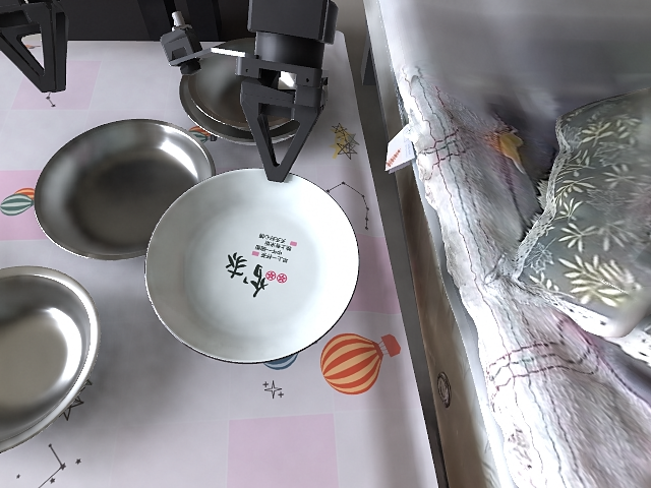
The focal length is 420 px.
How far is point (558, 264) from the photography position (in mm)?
382

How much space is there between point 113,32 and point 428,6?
2.332 ft

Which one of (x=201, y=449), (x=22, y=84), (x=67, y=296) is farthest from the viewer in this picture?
(x=22, y=84)

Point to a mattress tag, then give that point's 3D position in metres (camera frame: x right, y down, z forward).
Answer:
(396, 155), at (0.090, -0.113, 0.538)

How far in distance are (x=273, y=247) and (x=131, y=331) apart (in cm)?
16.7

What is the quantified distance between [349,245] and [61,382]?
0.953ft

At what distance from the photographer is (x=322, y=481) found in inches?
14.37

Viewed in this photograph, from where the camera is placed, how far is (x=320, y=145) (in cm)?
54.4

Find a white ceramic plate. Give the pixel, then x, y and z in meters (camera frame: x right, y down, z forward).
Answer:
(255, 239), at (-0.064, -0.004, 0.388)

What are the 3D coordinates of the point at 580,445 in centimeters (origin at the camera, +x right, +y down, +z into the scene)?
(20.3, 16.1, 33.8)

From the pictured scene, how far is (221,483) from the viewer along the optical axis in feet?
1.179

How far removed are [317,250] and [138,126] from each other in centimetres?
28.5

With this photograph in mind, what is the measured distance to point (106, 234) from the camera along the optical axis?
46.3cm

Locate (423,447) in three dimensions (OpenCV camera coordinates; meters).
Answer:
(0.092, 0.192, 0.399)

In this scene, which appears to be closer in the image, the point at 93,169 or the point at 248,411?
the point at 248,411

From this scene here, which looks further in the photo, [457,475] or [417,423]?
[457,475]

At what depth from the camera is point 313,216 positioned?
1.294 feet

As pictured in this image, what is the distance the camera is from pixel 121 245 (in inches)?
17.98

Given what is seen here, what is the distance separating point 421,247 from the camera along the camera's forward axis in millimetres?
612
